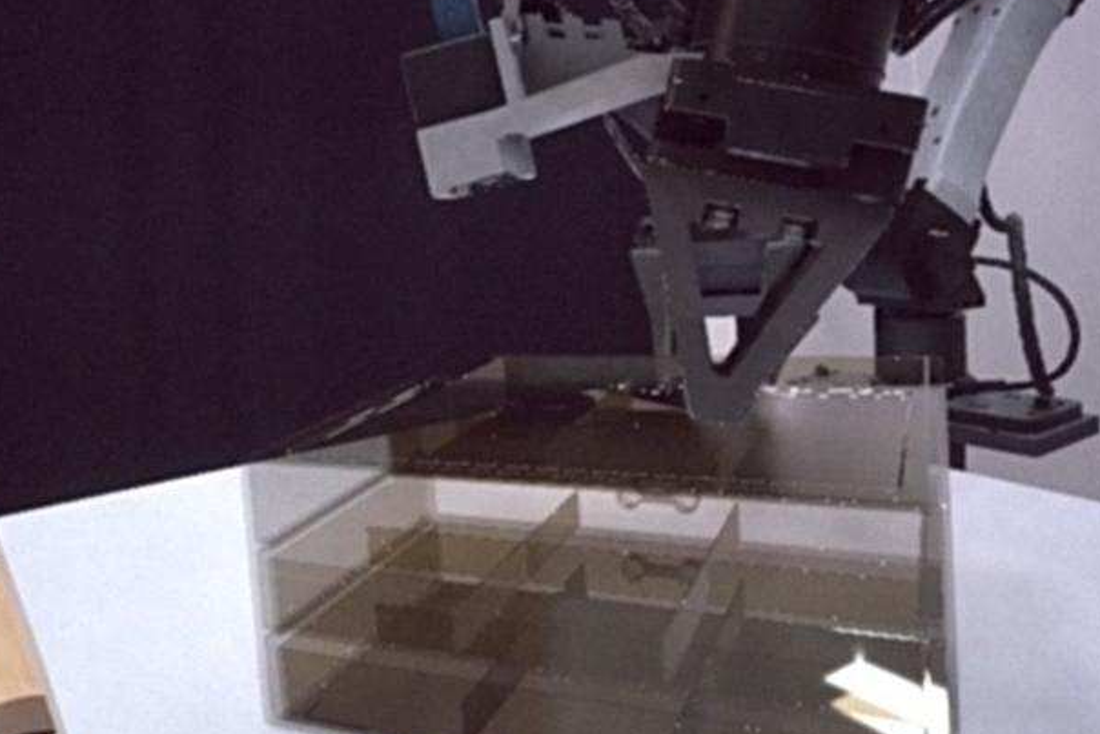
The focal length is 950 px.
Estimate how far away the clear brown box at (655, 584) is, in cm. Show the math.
True size ~ 23.0 cm
Endpoints: (251, 584), (953, 584)
Size in pixels = 953 - 251 = 702 px
Distance from the camera = focal length * true size / size in pixels = 950 * 23.0 / 702 = 31.1 cm
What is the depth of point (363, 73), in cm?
168.8
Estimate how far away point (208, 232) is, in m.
1.553
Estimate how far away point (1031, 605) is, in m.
0.403
